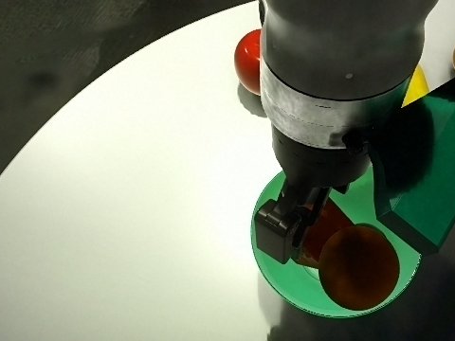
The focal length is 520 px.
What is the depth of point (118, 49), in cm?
161.2
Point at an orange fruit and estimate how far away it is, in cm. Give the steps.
Location: (359, 284)
Opposite edges: (328, 238), (387, 297)
Size in pixels = sqrt((387 - 328)^2 + (297 - 238)^2) = 83 px
Real size: about 6.8 cm
Distance from the camera = focal length * real size / size in pixels = 520 * 6.8 / 83 = 42.6 cm
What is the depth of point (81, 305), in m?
0.55
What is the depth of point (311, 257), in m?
0.49
